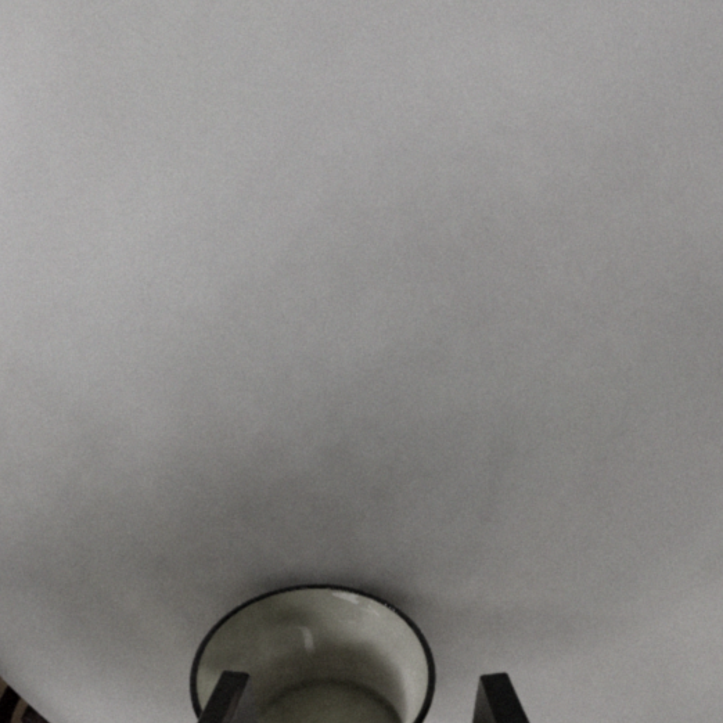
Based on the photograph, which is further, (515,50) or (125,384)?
(125,384)

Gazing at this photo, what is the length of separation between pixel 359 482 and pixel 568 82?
0.575 feet

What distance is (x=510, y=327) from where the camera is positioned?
16.1 centimetres

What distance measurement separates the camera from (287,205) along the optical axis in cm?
15.0

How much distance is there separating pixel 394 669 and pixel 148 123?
252 millimetres

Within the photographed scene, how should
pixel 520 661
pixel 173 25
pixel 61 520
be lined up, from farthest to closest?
pixel 520 661 → pixel 61 520 → pixel 173 25

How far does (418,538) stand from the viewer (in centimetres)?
18.6

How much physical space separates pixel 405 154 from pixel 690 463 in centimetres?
18.8

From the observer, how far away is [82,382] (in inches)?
6.64

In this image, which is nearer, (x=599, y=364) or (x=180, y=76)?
(x=180, y=76)

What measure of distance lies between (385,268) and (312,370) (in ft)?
0.149

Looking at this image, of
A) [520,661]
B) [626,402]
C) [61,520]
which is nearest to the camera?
[626,402]

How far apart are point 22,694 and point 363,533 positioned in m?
0.380

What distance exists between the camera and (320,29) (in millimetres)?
132

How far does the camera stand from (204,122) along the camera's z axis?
5.58 inches

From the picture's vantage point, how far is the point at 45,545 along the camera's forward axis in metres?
0.194

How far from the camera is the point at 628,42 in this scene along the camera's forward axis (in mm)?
129

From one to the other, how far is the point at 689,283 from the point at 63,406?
27.2 cm

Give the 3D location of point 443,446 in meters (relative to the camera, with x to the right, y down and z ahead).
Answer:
(0.032, 0.033, 0.174)

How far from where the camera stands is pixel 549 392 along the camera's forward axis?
0.550 feet

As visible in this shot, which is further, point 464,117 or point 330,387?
point 330,387

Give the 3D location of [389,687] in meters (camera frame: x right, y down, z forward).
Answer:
(0.014, 0.162, 0.188)

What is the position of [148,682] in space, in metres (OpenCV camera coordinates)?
(-0.139, 0.207, 0.224)
